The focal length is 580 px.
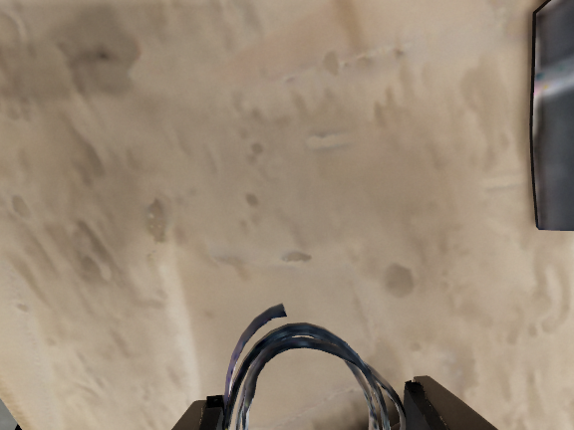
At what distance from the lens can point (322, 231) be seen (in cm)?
16.9

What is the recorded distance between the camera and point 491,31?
145mm

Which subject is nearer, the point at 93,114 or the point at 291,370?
the point at 93,114

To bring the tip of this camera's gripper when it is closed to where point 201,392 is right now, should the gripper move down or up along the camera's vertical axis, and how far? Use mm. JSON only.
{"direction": "down", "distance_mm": 26}

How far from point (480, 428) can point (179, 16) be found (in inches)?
4.52

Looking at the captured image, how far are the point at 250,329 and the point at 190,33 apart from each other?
0.289ft

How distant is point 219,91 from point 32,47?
0.159ft

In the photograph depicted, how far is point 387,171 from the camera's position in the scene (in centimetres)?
16.1

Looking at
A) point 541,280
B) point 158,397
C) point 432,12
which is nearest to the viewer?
point 432,12

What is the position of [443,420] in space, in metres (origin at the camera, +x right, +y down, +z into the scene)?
(0.021, 0.027, 0.077)

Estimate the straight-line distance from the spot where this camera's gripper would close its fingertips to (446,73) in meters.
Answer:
0.10

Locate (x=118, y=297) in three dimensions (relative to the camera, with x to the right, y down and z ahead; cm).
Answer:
(-5.3, 2.6, 17.9)

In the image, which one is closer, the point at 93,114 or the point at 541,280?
the point at 93,114

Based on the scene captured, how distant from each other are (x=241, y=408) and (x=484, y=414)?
0.14 meters

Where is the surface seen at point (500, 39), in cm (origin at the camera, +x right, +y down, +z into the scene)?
(5.3, -4.4, 14.6)

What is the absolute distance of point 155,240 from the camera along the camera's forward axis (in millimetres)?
170

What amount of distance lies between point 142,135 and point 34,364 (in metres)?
0.09

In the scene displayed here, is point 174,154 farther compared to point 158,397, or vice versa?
point 158,397

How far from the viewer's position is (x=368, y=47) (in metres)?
0.15

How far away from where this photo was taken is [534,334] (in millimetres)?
185

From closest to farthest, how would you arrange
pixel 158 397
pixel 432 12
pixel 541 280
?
pixel 432 12
pixel 541 280
pixel 158 397

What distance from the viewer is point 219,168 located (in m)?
0.16

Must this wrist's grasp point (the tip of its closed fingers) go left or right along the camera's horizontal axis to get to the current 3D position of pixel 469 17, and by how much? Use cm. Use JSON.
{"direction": "right", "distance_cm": 4.0}

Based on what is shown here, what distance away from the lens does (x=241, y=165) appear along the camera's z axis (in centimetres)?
16.0

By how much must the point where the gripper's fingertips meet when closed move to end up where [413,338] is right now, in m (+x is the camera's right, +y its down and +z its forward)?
(0.036, 0.006, 0.089)

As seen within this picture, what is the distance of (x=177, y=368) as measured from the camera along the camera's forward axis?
19.1cm
